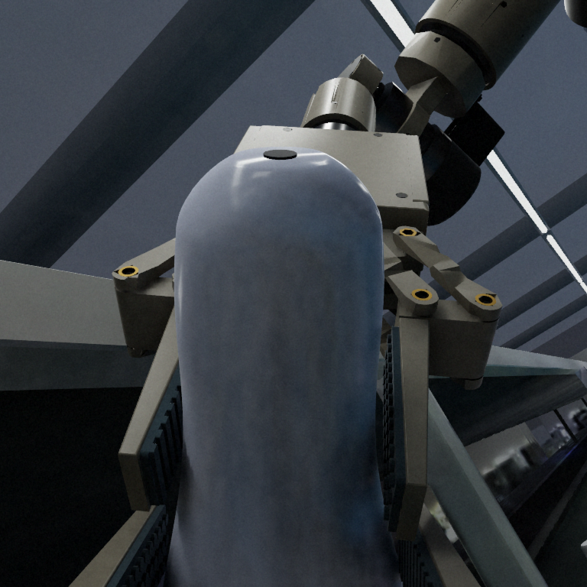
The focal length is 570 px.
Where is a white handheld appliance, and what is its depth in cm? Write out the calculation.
Location: (252, 445)
Edge pixels: (179, 366), (378, 366)
Size in the image = 378 - 179 = 199 px
Real size ≈ 4.2 cm
Depth = focal length * real size / size in the image = 570 * 4.2 / 199 = 12.0 cm
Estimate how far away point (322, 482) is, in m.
0.128
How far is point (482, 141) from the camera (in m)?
0.412
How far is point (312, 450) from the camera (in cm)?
12.3
